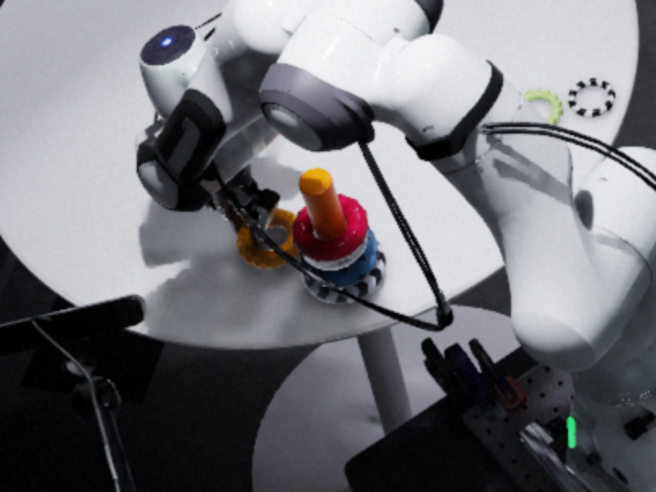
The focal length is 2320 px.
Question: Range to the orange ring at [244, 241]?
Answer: 9.5 feet.

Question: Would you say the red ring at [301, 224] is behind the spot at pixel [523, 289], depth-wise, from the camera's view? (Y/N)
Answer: Y.

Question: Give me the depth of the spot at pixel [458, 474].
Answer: 8.7 feet.

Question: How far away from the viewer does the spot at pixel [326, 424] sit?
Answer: 13.1 feet.

